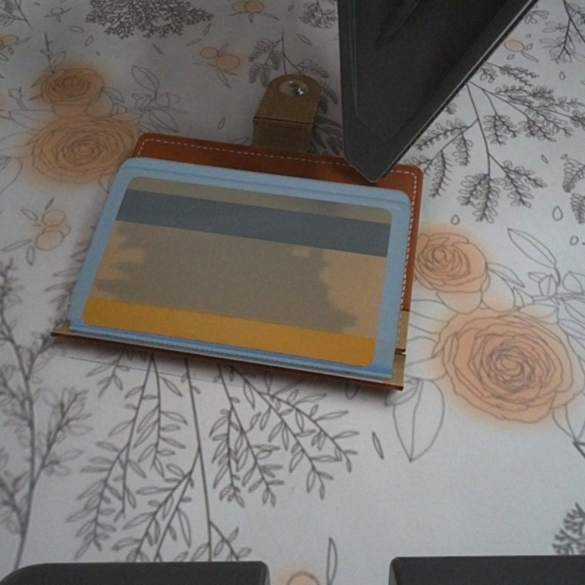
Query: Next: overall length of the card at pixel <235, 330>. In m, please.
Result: I'd guess 0.085 meters.
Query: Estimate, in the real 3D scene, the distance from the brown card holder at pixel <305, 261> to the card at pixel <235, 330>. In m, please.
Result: Straight line: 0.030 meters.
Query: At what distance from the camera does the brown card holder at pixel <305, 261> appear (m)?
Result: Estimated at 0.204 meters.
